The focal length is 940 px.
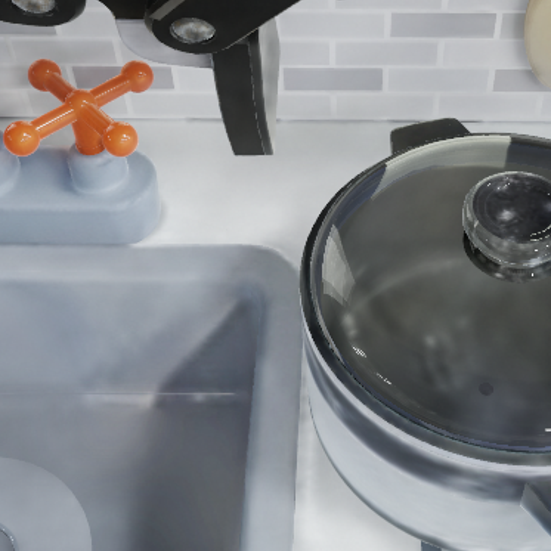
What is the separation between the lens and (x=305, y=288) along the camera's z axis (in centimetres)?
27.2

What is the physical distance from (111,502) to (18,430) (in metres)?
0.05

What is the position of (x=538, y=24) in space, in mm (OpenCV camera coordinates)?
(103, -99, 356)

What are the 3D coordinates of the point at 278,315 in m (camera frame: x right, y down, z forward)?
(0.001, 0.014, 0.342)

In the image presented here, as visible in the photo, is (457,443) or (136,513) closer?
(457,443)

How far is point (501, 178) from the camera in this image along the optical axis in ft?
0.84

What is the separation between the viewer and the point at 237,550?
0.36m

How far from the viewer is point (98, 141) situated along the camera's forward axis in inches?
13.69

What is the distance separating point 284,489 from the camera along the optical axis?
0.979ft

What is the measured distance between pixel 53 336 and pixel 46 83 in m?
0.10

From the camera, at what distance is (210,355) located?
39.0 centimetres

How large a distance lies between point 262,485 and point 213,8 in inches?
8.48

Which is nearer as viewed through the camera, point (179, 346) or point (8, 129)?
point (8, 129)

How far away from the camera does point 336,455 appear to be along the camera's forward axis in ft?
0.95

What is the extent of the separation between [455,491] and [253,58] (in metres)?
0.16

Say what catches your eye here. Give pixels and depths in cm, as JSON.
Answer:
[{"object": "orange cross-shaped tap handle", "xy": [95, 141], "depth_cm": 34.7}, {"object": "grey pot", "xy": [417, 489], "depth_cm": 26.2}, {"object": "pot lid", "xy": [526, 259], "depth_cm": 24.2}]

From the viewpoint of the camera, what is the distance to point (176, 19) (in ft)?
0.36

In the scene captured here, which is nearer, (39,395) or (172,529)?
(172,529)
